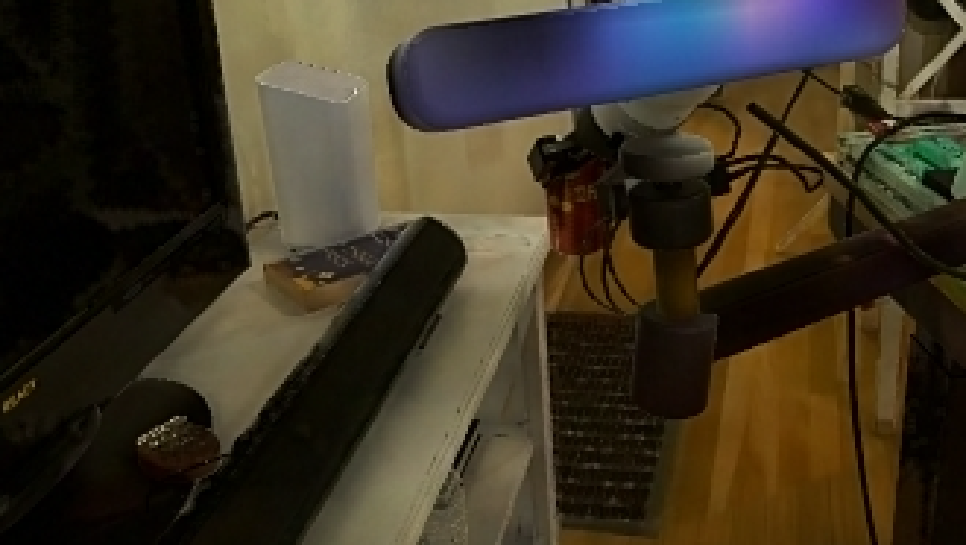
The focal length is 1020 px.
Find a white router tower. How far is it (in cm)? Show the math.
Pixel: (317, 139)
Edges: (269, 160), (371, 143)
Size in the image = sqrt((371 - 269)**2 + (160 - 143)**2) = 103 px
True size ~ 11.6 cm
Depth = focal length * true size / size in the image = 1020 * 11.6 / 103 = 114.9 cm
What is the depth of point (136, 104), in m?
0.866
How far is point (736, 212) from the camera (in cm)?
79.7
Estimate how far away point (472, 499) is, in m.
1.263
